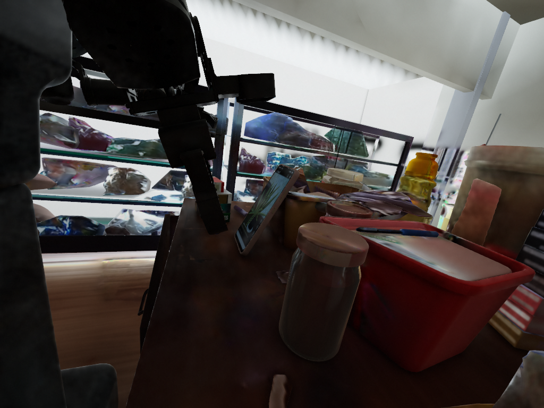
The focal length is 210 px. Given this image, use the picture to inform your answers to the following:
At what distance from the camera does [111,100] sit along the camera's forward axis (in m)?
0.69

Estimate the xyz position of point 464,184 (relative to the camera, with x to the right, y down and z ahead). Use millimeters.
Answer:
(318, -32, 352)

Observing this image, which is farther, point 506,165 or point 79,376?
point 79,376

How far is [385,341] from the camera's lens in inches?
8.36

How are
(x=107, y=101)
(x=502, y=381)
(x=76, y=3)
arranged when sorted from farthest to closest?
(x=107, y=101) > (x=502, y=381) > (x=76, y=3)

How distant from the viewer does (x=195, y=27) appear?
0.759 ft

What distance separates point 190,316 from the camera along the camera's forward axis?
226mm

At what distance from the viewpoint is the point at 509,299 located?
0.27 meters

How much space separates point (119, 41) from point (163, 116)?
0.317 ft

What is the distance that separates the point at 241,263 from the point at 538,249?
372mm

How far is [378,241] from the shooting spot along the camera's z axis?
0.737ft

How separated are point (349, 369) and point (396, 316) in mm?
65

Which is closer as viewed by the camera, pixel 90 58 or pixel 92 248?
pixel 90 58

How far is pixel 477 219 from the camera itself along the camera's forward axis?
0.28 meters

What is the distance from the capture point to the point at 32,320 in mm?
355

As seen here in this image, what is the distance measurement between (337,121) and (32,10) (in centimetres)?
155.5

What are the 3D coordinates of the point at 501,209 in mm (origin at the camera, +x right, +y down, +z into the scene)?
(317, 8, 294)

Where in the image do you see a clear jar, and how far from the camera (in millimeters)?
[305,297], 182 millimeters

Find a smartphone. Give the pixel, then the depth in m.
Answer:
(282, 178), 0.363 m
